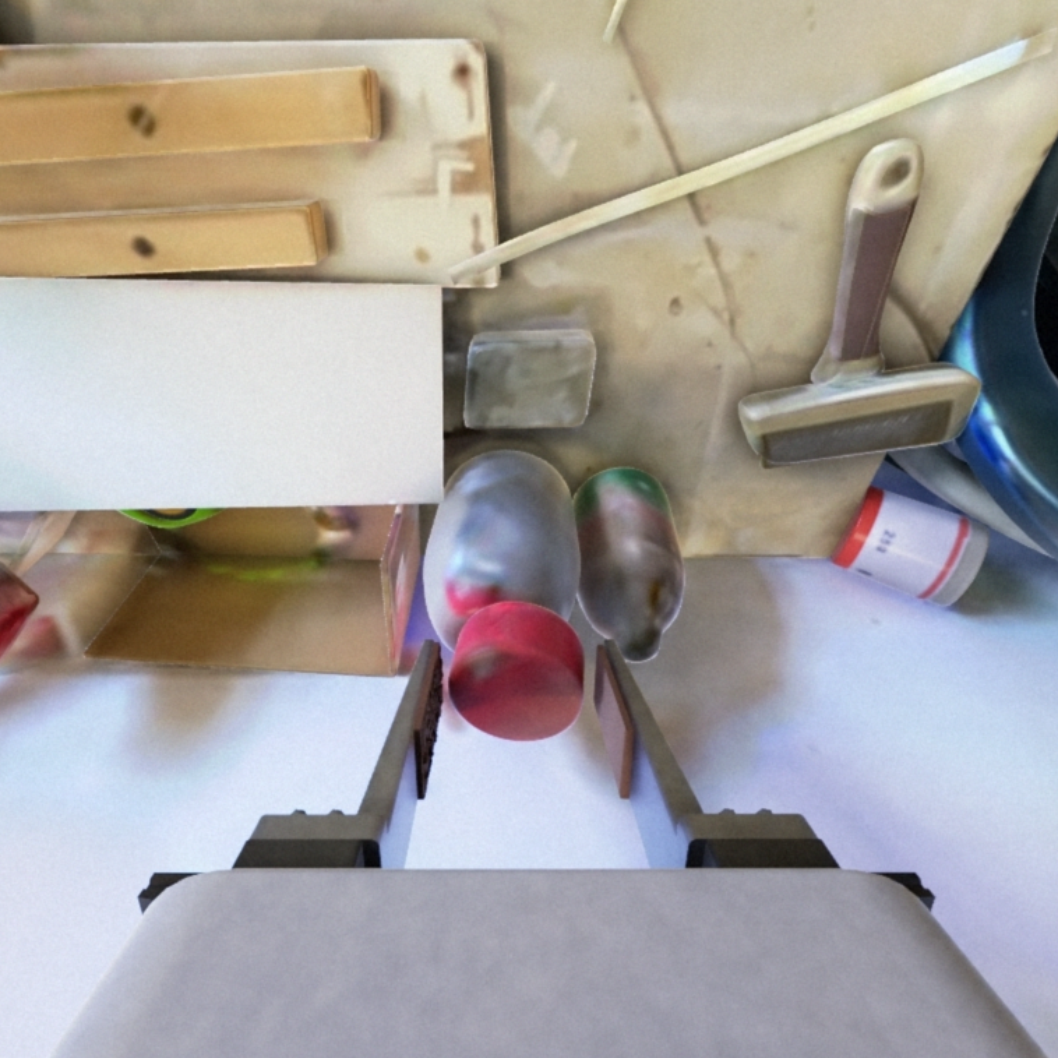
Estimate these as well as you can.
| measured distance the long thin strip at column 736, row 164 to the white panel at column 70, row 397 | 28.5 cm. |
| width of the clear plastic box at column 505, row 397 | 5.9 cm. |
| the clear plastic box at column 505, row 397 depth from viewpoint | 24.3 cm. |
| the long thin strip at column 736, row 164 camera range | 19.9 cm. |
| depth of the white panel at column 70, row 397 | 21.4 cm. |
